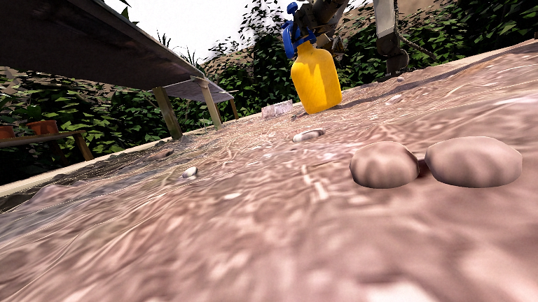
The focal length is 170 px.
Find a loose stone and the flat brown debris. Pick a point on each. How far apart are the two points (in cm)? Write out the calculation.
Loose stone: at (307, 135), depth ≈ 23.4 cm
Flat brown debris: at (157, 156), depth ≈ 45.1 cm
Gap across the image ≈ 35.1 cm
Depth gap = 45.1 − 23.4 = 21.7 cm
Total distance = √(gap across the image² + depth gap²) = √(35.1² + 21.7²) = 41.3 cm
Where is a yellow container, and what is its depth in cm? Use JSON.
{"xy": [310, 87], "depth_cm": 51.5}
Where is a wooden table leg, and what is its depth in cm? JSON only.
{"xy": [210, 105], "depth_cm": 122.7}
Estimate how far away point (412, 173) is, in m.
0.079
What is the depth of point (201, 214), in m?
0.116
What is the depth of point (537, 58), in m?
0.199
